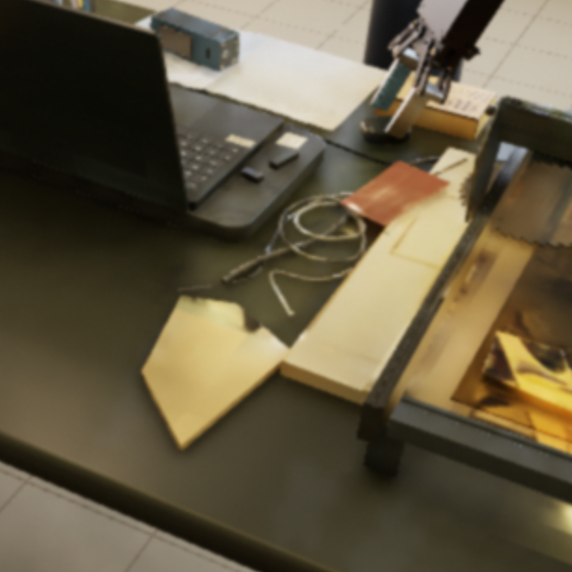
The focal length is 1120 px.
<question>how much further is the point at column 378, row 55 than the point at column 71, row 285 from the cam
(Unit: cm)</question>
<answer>66.3</answer>
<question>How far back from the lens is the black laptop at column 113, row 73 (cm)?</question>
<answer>107.7</answer>
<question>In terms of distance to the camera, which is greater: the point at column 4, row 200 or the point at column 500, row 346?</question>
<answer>point at column 4, row 200</answer>
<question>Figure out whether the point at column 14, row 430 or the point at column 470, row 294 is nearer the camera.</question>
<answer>point at column 14, row 430</answer>
